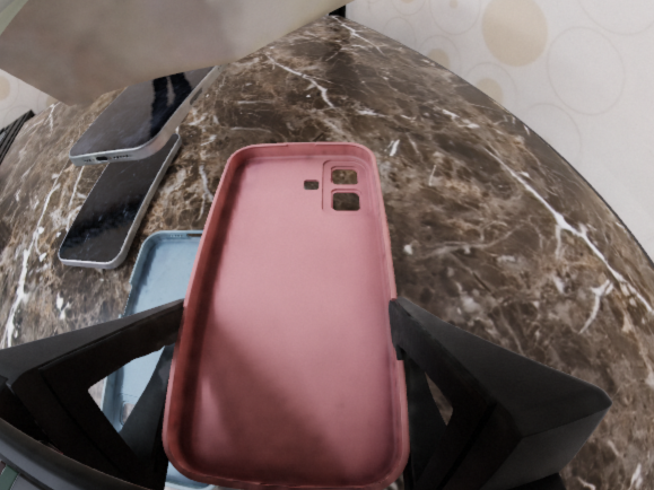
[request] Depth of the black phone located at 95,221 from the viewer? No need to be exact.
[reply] Approx. 19 centimeters.
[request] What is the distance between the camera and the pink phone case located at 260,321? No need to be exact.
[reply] Approx. 10 centimeters.
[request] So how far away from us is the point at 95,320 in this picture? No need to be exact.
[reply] Approx. 16 centimeters.
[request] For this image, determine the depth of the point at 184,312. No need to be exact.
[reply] Approx. 10 centimeters.
